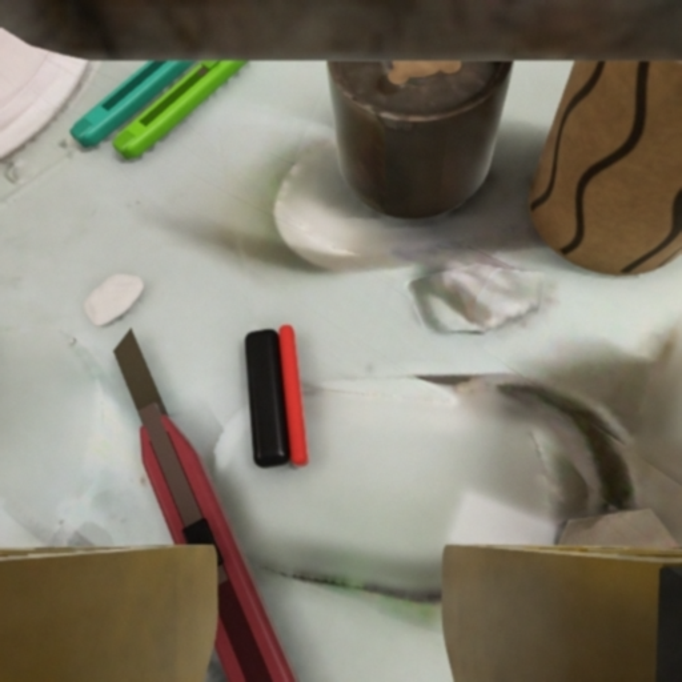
> Checking: how far is the spot at pixel (642, 95) from my camera right now?
~159 mm.
> What distance is there between the crumpled clear scrap @ (472, 289) and the red utility knife @ (196, 512)?
~131 mm.
> Has the lime green utility knife @ (181, 107) got more than 610 mm of space between it and the camera?
No.
> How far into the scene is the crumpled clear scrap @ (472, 289), counting from the camera?
~228 mm.
> Between the lime green utility knife @ (181, 107) and the teal utility knife @ (131, 88), what's the distance?
~28 mm.
> For the teal utility knife @ (131, 88) and the red utility knife @ (196, 512), which is farther from the camera?
The teal utility knife.
